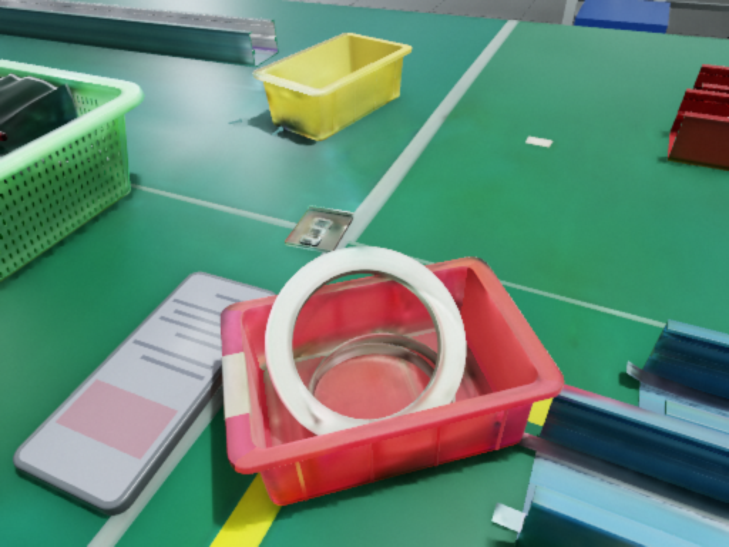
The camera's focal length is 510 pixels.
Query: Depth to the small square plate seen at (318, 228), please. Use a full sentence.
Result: The camera sees the small square plate seen at (318, 228) at a depth of 0.399 m.
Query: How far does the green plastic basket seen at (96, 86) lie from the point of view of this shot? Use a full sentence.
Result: In camera coordinates, the green plastic basket seen at (96, 86) has a depth of 0.421 m.
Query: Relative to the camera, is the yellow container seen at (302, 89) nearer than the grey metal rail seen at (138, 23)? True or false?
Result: true
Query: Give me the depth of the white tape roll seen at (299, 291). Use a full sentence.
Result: From the viewpoint of this photo, the white tape roll seen at (299, 291) is 0.267 m away.
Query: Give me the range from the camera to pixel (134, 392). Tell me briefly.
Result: Pixel (134, 392) appears at a camera distance of 0.283 m.
